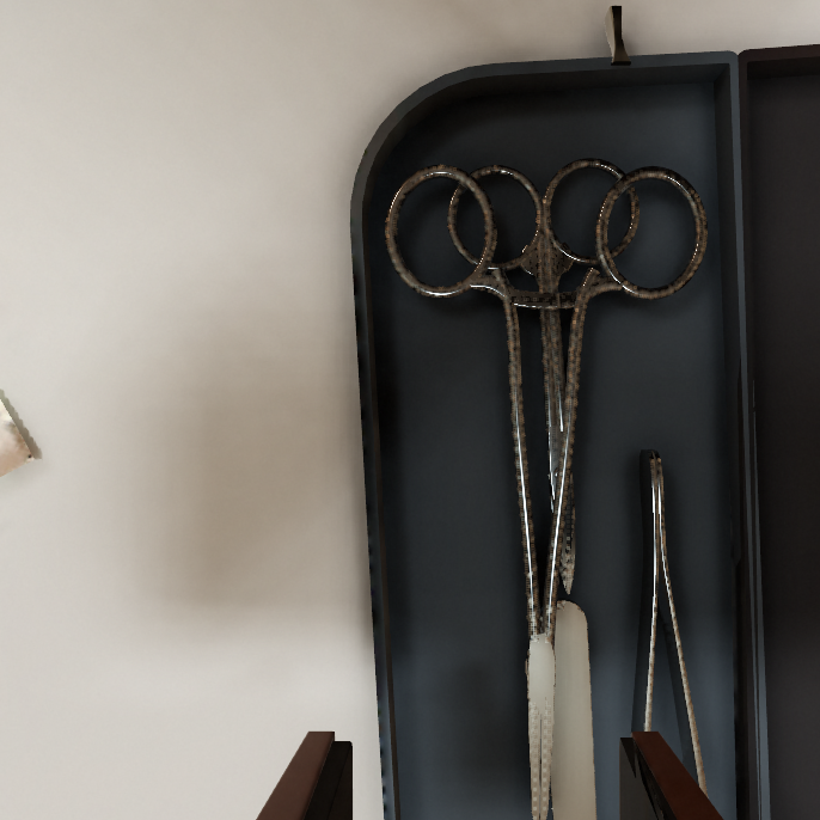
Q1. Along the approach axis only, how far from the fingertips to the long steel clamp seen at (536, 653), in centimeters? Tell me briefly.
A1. Around 5.3 centimeters to go.

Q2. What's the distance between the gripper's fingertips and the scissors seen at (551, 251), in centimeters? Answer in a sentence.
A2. The gap is 11.8 centimeters.

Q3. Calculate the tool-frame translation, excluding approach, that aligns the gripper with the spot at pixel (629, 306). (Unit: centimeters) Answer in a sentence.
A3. The in-plane displacement from the gripper axis to the spot at pixel (629, 306) amounts to 3.9 centimeters right and 8.9 centimeters up.

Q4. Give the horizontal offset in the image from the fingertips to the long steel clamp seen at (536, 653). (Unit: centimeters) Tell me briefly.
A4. 1.5 centimeters right or so.

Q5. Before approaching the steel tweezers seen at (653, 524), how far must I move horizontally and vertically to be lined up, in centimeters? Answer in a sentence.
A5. The move is 4.3 centimeters right and 3.6 centimeters up.

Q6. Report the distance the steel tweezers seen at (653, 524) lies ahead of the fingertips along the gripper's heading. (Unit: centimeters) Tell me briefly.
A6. Roughly 5.0 centimeters.

